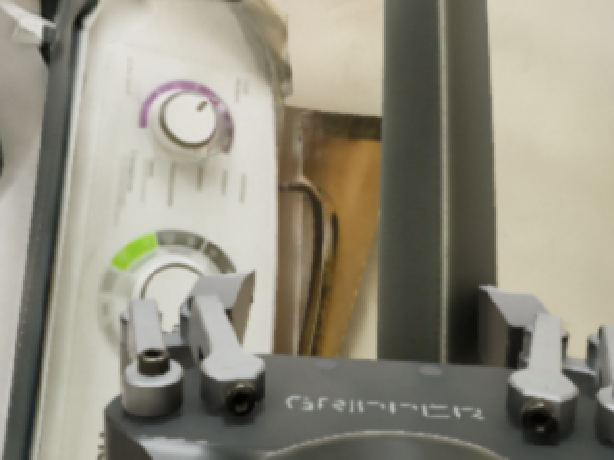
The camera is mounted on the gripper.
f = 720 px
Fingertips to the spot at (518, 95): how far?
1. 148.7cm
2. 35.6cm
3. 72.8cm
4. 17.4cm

2

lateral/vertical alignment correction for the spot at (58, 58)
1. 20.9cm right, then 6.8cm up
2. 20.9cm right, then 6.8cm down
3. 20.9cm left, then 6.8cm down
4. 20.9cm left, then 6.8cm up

4

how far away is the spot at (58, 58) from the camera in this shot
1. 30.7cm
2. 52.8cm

2

